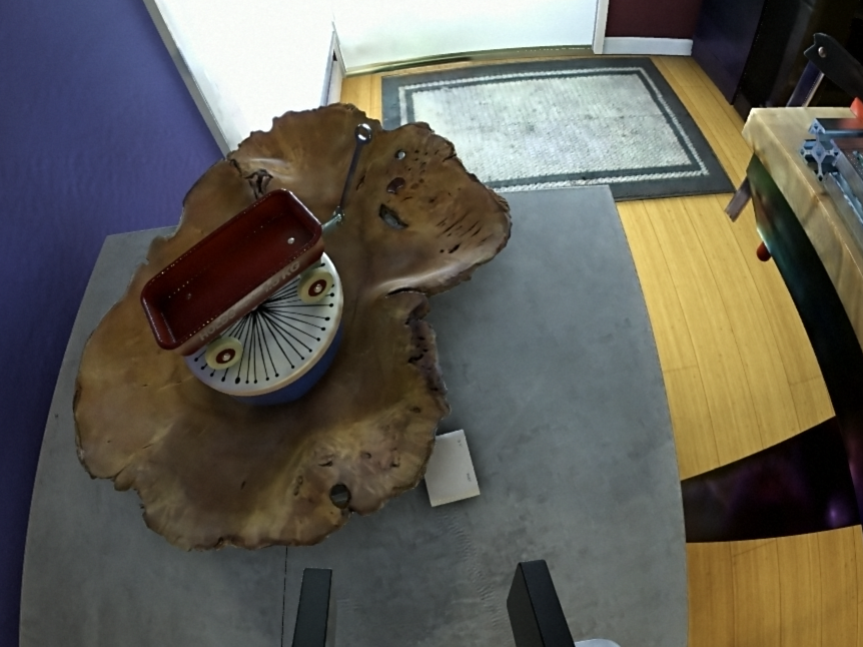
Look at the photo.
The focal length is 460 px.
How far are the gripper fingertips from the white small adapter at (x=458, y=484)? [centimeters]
12.2
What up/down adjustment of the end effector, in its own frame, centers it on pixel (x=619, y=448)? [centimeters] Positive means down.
+4.6
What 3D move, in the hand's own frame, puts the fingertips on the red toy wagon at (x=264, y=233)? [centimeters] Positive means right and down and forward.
-7.6, -6.2, +16.7
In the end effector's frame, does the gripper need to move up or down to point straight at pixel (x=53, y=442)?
down
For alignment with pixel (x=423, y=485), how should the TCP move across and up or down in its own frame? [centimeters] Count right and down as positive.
+1.2, +6.6
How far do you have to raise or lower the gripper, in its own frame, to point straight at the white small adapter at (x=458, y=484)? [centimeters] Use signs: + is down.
+5.7
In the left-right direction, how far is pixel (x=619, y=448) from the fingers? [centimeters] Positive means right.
+12.1
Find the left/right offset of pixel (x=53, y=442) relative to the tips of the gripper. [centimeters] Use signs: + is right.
-26.7
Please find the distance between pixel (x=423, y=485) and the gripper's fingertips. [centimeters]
13.2
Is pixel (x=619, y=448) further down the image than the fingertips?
no
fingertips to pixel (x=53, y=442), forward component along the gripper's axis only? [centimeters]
15.4
